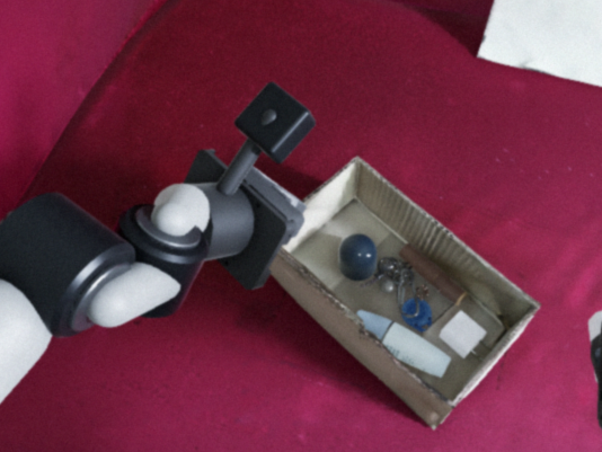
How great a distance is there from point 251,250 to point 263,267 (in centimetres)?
1.6

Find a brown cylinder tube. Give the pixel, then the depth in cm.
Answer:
(426, 264), 59.4 cm

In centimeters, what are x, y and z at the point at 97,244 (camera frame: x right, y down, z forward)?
(-10.7, 1.0, 34.4)

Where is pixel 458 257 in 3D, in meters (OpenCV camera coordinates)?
(0.138, 0.028, 0.564)

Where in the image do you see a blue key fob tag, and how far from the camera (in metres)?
[417, 321], 0.581 metres

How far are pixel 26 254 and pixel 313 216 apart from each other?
0.32 meters

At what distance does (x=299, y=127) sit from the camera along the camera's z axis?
1.483 ft

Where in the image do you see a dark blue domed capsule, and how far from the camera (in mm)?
(365, 254), 577 mm

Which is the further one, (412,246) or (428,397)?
(412,246)

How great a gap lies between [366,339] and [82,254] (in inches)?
10.23

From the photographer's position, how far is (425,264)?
1.951ft

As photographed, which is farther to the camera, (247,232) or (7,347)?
(247,232)

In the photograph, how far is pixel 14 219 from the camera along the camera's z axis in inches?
13.41

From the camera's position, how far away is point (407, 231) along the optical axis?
1.980 ft

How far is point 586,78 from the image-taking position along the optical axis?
2.282ft

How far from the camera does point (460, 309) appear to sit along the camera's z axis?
584mm

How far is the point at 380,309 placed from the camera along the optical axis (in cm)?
59.2

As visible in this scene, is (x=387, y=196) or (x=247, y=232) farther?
(x=387, y=196)

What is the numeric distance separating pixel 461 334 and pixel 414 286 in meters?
0.06

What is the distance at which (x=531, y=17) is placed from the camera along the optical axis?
2.276 feet

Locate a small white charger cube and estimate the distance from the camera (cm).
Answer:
(456,337), 55.2 cm
